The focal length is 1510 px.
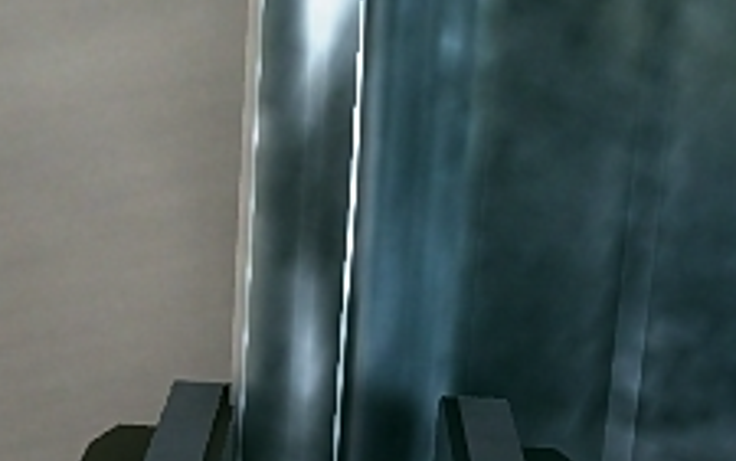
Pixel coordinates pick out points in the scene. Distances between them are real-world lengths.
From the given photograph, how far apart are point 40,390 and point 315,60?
0.072m

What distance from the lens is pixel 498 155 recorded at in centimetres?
15.3

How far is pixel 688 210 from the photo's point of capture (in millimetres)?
155

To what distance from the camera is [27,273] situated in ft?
0.603

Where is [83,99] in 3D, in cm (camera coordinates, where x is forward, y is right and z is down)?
(17.8, -3.4, -1.5)

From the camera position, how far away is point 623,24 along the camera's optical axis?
0.150 m

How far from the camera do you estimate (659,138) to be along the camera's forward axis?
153mm

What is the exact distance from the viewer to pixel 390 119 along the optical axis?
0.461 feet

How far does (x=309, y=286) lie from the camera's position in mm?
142

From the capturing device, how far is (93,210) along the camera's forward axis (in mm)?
182

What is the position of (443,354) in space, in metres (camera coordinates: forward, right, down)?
(0.157, 0.008, 0.013)

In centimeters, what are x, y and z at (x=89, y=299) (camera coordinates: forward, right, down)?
(18.5, -3.4, 0.8)

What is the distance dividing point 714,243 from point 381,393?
0.038 m

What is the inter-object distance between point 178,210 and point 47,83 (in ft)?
0.071

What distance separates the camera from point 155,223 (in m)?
0.182
